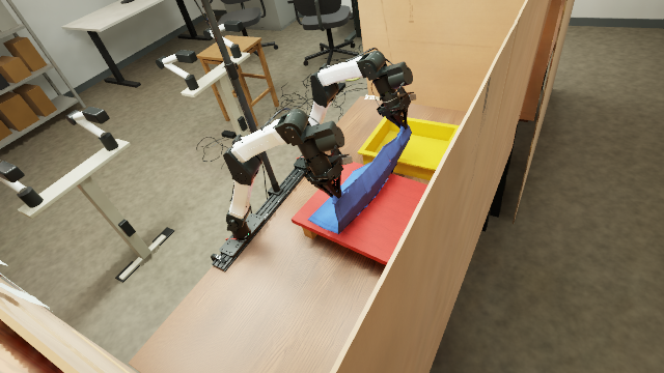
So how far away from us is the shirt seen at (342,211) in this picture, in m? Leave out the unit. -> 1.16
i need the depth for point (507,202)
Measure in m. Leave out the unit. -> 2.31
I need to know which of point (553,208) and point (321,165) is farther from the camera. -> point (553,208)
